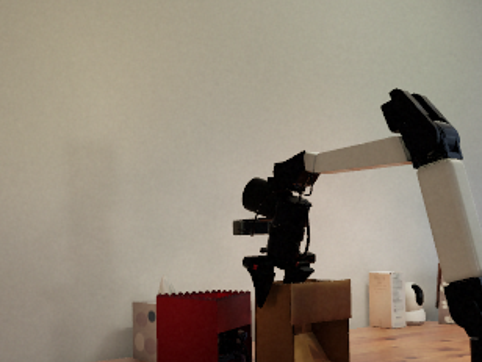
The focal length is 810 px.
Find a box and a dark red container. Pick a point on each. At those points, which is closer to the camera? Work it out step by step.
Box: at (381, 303), depth: about 218.8 cm
Dark red container: at (196, 343), depth: about 146.0 cm
Comparison: 146.0 < 218.8
Closer: dark red container
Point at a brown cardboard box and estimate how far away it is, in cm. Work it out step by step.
Position in the image: (310, 331)
Edges: (255, 333), (348, 333)
Span in pixels = 348 - 255 = 93 px
Actual span: about 17.8 cm
Depth = focal length * actual span / span in pixels = 810 * 17.8 / 93 = 155.0 cm
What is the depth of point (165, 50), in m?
1.894
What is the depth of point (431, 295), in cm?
240.3
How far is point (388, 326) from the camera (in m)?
2.163
